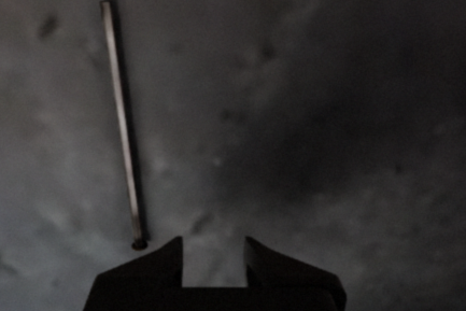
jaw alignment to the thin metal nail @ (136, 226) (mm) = left by 39, up by 2
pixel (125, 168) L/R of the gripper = left
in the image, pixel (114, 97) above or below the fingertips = above
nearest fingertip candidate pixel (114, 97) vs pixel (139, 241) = pixel (139, 241)
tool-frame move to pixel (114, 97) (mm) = left by 44, up by 68, forward by 17
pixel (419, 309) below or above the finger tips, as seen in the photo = below
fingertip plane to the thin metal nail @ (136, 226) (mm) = 17
